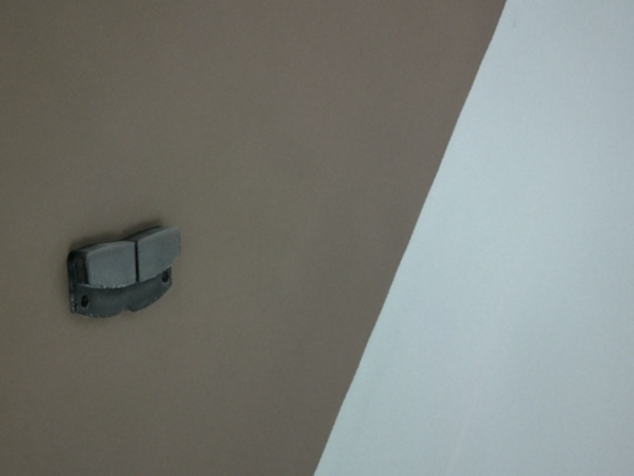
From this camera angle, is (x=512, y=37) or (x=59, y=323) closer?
(x=59, y=323)

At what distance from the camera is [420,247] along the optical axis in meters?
1.60

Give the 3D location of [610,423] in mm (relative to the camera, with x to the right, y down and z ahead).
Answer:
(228, 144, 1858)

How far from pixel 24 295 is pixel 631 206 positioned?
0.76 m

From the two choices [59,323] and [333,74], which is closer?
[59,323]

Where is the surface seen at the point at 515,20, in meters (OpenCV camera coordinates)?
(0.142, -0.156, 1.710)

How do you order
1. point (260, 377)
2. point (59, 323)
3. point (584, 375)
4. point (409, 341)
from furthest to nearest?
1. point (584, 375)
2. point (409, 341)
3. point (260, 377)
4. point (59, 323)

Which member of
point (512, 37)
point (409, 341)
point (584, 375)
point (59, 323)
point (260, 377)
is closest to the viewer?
point (59, 323)

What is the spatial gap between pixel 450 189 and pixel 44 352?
0.45 metres

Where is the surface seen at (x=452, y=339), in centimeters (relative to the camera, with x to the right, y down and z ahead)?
(9.3, 7.0, 163.7)

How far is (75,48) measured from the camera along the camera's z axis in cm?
127.8

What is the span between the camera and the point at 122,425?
1320 millimetres

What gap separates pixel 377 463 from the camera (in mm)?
1555

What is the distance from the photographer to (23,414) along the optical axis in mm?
1247

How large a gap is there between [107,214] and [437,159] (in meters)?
0.36

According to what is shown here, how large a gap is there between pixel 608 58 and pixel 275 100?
1.560ft

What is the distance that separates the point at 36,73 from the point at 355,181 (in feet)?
1.07

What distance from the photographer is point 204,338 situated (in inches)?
54.49

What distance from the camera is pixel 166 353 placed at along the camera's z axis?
4.440 ft

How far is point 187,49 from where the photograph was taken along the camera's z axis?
1365 millimetres

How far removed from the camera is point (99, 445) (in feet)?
4.27

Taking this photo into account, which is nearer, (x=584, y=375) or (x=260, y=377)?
(x=260, y=377)

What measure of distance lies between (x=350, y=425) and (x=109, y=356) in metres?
0.26
